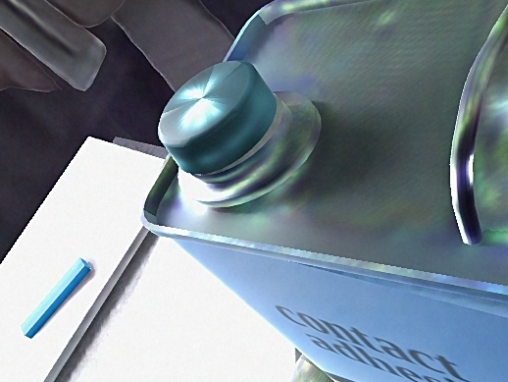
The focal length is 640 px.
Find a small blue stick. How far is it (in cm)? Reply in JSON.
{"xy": [67, 289], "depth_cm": 71.6}
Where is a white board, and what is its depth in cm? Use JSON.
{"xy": [109, 191], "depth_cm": 78.7}
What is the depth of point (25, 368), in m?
0.697
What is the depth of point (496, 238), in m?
0.151
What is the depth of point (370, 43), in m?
0.215
